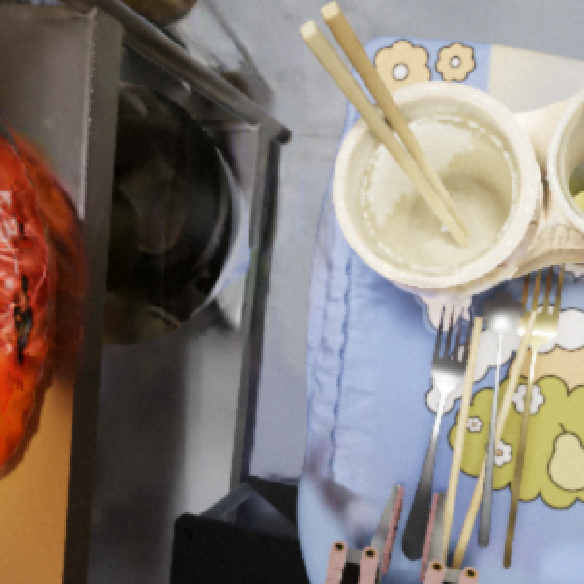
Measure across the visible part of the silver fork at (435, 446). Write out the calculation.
True size ≈ 14.8 cm
Opposite edges: (416, 560), (450, 358)
Size in the image = √((450 - 416)² + (560 - 358)²) = 205 px
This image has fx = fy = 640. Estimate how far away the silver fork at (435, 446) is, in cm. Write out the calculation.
Distance from the camera = focal length · true size / size in the image = 640 · 14.8 / 205 = 46.2 cm
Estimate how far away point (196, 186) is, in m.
0.777
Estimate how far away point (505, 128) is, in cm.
26.3
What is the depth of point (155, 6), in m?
0.939
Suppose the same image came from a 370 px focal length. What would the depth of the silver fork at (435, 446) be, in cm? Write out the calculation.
Distance from the camera = focal length · true size / size in the image = 370 · 14.8 / 205 = 26.7 cm
